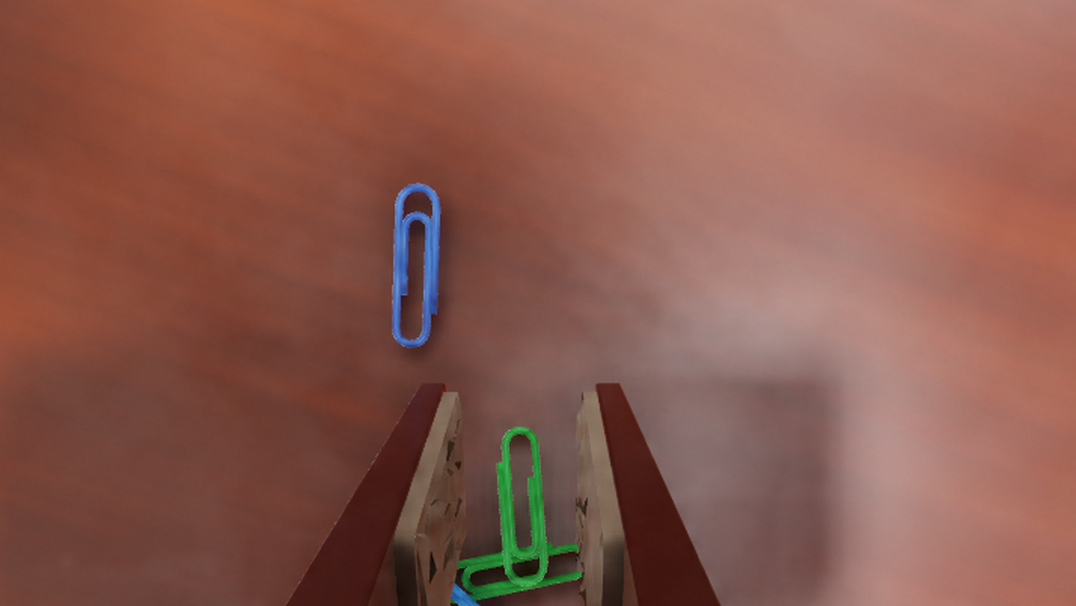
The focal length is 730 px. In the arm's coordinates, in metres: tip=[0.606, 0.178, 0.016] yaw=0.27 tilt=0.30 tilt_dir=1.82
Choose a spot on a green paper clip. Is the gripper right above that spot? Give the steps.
Green paper clip: pixel (508, 547)
Spot straight below the gripper: (524, 439)
Gap right in the image ≈ -0.003 m
Gap up in the image ≈ -0.019 m
Image right, in the arm's axes = (cos(yaw), sin(yaw)) = (cos(0.27), sin(0.27)) = (0.964, 0.267)
Image up, in the arm's axes = (-sin(yaw), cos(yaw)) = (-0.267, 0.964)
Move = gap right × image right + gap up × image up = -0.003 × (0.964, 0.267) + (-0.019) × (-0.267, 0.964) = (0.002, -0.019) m
Target = tip + move = (0.606, 0.178) + (0.002, -0.019) = (0.608, 0.159) m
Distance to move = √(0.002² + (-0.019)²) = 0.019 m
Lined up (within 0.02 m)? 0.019 < 0.02, so yes
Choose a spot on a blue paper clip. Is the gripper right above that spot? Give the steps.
Blue paper clip: pixel (403, 243)
Spot straight below the gripper: (524, 439)
Gap right in the image ≈ -0.020 m
Gap up in the image ≈ 0.035 m
Image right, in the arm's axes = (cos(yaw), sin(yaw)) = (cos(0.27), sin(0.27)) = (0.964, 0.267)
Image up, in the arm's axes = (-sin(yaw), cos(yaw)) = (-0.267, 0.964)
Move = gap right × image right + gap up × image up = -0.020 × (0.964, 0.267) + 0.035 × (-0.267, 0.964) = (-0.029, 0.028) m
Target = tip + move = (0.606, 0.178) + (-0.029, 0.028) = (0.577, 0.206) m
Distance to move = √((-0.029)² + 0.028²) = 0.040 m
Lined up (within 0.02 m)? 0.040 ≥ 0.02, so no
